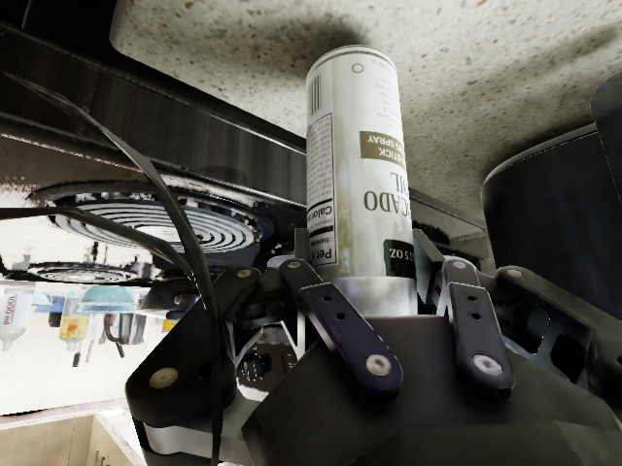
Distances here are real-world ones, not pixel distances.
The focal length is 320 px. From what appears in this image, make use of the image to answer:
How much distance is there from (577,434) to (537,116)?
290 mm

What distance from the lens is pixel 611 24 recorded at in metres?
0.18

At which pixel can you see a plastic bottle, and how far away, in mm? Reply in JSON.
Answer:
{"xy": [13, 315], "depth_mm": 1296}

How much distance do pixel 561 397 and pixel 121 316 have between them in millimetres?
1726

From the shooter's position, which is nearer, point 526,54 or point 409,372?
point 409,372

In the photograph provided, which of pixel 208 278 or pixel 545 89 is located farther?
pixel 545 89

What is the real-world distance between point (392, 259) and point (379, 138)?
2.29 inches

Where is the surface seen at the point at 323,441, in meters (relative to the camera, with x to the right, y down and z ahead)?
(0.002, 0.041, 0.062)

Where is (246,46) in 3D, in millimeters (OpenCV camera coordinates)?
(-38, -109, 185)

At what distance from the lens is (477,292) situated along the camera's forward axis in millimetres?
99

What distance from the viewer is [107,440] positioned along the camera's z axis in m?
1.32

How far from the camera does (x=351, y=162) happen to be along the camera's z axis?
14.6cm

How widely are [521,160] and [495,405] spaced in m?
0.28

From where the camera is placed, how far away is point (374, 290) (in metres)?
0.13

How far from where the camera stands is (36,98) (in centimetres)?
15.8

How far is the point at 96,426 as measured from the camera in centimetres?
151.6

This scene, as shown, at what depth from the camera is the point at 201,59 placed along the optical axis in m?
0.19

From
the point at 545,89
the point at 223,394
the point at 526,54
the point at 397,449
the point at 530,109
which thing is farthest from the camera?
the point at 530,109
